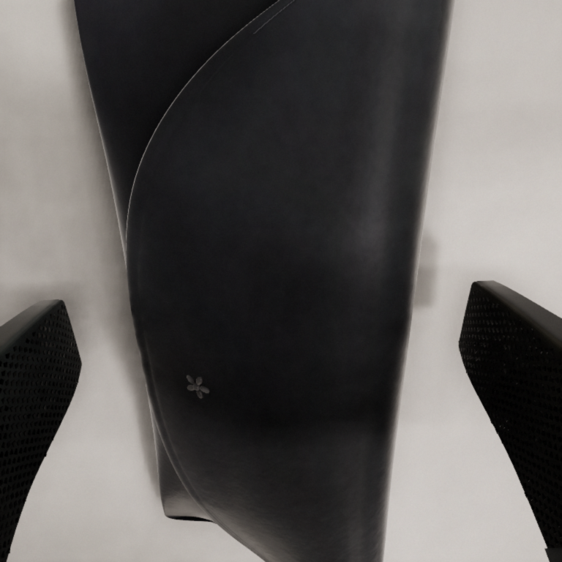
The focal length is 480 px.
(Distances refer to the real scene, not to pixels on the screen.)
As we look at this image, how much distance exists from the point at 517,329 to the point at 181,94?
8.0cm

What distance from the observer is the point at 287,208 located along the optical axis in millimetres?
83

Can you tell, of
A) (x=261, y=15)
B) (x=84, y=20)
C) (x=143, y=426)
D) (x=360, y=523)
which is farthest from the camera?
(x=143, y=426)

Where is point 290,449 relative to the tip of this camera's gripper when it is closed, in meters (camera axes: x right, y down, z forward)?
(0.005, 0.028, -0.014)

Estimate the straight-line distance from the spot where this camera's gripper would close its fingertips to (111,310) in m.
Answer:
0.047

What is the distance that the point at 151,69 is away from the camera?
3.62 inches

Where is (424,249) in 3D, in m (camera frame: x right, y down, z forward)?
(0.039, -0.009, 0.132)

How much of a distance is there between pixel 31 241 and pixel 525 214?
131mm

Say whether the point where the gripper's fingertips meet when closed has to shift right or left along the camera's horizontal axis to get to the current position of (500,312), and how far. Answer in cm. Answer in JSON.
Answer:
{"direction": "right", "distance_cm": 5.1}

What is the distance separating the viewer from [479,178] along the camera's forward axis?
0.124 metres

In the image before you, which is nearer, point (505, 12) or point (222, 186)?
point (222, 186)

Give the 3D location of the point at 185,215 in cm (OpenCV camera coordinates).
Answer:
(-1.8, -1.2, 8.9)

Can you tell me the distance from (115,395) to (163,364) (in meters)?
0.051

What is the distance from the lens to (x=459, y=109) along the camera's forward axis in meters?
0.116

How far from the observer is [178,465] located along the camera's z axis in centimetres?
12.6

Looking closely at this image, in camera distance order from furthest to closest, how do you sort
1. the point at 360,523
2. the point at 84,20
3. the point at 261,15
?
the point at 360,523, the point at 84,20, the point at 261,15

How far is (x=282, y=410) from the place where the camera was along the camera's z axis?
0.103 metres

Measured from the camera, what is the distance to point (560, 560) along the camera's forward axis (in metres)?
0.088

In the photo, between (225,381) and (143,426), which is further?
(143,426)

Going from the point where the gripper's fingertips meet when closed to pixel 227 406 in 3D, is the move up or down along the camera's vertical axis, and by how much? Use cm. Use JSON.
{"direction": "down", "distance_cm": 1.7}

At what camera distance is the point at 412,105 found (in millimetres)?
77

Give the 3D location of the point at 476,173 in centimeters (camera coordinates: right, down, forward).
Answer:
(5.0, -2.7, 12.4)

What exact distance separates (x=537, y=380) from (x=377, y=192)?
0.050 metres

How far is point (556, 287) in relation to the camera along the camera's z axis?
14.0cm

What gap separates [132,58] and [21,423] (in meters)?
0.076

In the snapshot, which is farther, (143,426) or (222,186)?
(143,426)
